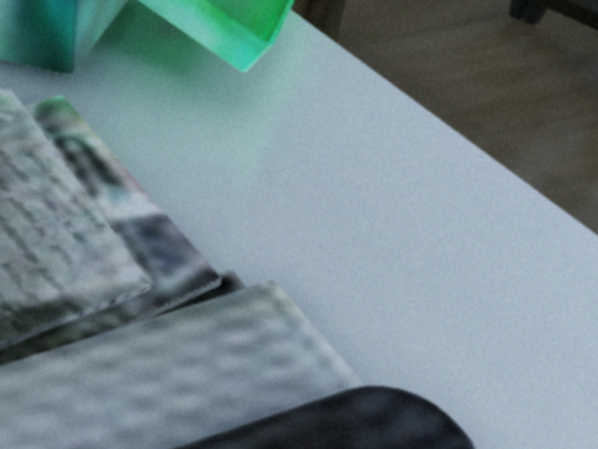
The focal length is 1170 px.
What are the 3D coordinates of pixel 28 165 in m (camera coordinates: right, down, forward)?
(-0.085, -0.019, 0.364)

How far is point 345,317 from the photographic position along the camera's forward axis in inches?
13.33

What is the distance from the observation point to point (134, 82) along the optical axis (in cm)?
43.3

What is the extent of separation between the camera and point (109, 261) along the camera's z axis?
1.078 ft

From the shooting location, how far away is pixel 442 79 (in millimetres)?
1903

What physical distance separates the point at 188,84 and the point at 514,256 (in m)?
0.14

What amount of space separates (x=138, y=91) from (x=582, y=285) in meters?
0.17

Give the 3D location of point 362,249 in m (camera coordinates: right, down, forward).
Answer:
(0.020, 0.008, 0.369)

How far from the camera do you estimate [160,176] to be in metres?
0.38

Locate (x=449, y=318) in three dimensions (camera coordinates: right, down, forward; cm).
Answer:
(4.4, 2.8, 34.7)

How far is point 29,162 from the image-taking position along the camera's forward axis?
0.37 meters

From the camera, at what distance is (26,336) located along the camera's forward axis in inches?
11.69

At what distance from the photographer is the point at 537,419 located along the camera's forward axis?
1.039 feet

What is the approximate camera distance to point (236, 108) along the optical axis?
0.43 metres
